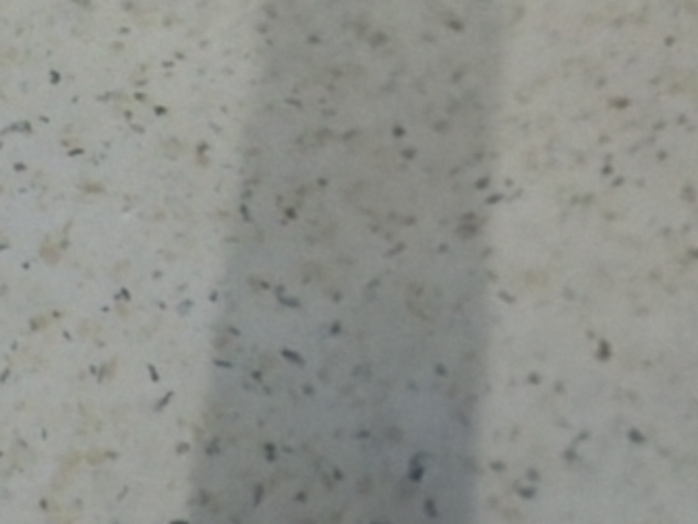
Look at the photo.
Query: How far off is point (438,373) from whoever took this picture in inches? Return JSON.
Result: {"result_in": 9.0}
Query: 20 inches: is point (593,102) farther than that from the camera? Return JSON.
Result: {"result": false}
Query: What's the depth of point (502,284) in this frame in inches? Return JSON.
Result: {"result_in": 9.4}
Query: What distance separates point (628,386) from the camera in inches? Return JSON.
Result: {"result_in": 9.0}
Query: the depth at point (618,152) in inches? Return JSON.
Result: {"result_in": 10.0}
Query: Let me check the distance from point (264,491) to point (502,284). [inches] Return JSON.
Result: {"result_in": 2.6}
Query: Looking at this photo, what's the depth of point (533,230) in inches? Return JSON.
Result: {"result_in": 9.6}
